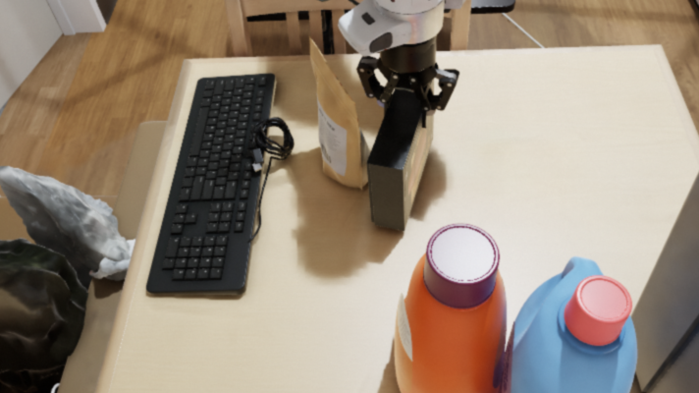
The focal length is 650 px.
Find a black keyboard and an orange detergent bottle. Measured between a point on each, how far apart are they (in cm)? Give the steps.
Black keyboard: pixel (185, 266), depth ≈ 95.9 cm
Orange detergent bottle: pixel (450, 372), depth ≈ 68.6 cm
Offset in the image plane ≈ 34.8 cm
Depth offset = 95.9 - 68.6 = 27.3 cm
Distance = √(offset in the image plane² + depth offset²) = √(34.8² + 27.3²) = 44.2 cm
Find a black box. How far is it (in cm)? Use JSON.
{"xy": [386, 187], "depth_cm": 90.8}
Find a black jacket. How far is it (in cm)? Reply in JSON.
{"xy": [35, 308], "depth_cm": 92.6}
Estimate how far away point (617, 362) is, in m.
0.59
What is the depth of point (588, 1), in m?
2.49
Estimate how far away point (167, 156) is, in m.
1.12
